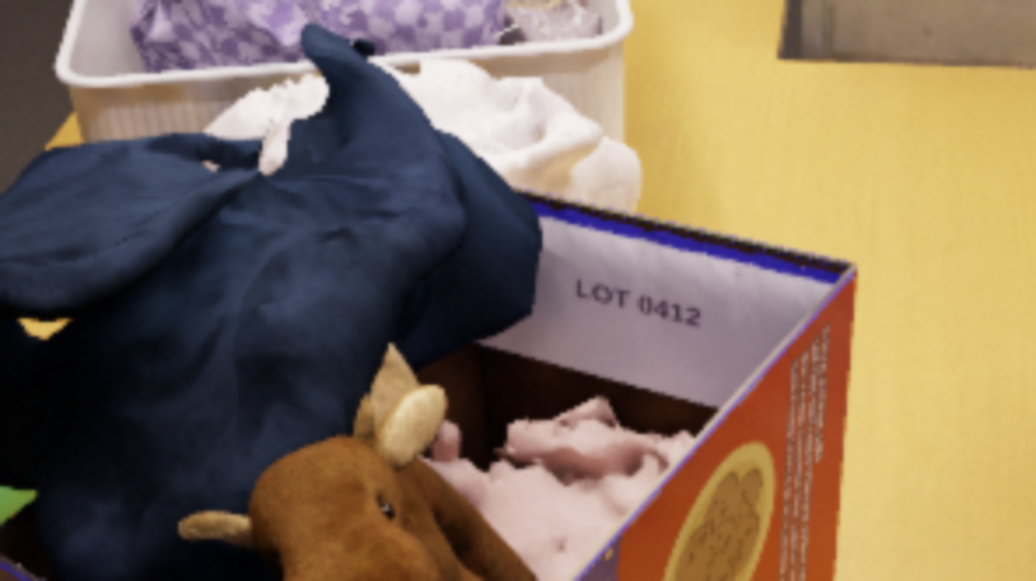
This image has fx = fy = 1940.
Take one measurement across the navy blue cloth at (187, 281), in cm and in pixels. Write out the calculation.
True span ≈ 18.7 cm
Edges: (9, 486), (377, 66)
Span in pixels = √((377 - 9)² + (486 - 66)²) = 558 px
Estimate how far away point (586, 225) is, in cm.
69.7
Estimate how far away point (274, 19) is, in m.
1.060
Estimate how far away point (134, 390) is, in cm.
54.7
